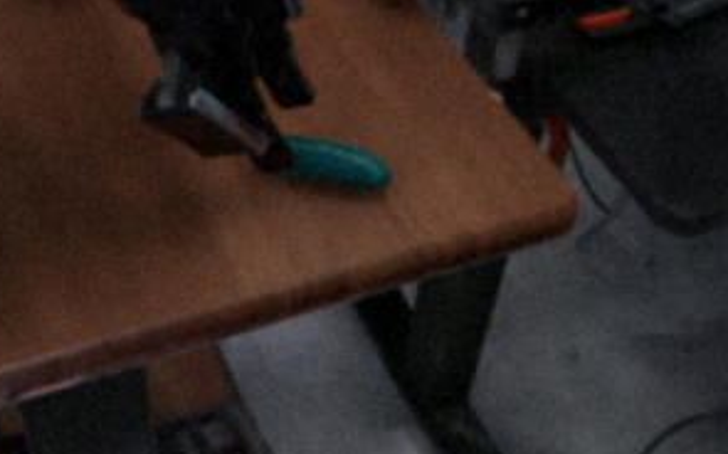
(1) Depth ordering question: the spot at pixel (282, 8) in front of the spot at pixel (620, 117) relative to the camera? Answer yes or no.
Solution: Yes.
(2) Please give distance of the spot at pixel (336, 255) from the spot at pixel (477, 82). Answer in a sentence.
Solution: Taking depth into account, the spot at pixel (336, 255) and the spot at pixel (477, 82) are 6.6 inches apart.
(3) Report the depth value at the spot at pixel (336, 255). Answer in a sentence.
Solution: The image puts the spot at pixel (336, 255) at a depth of 21.2 inches.
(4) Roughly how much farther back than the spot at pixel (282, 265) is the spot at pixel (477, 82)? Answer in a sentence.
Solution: Along the optical axis, the spot at pixel (477, 82) is offset behind the spot at pixel (282, 265) by 4.4 inches.
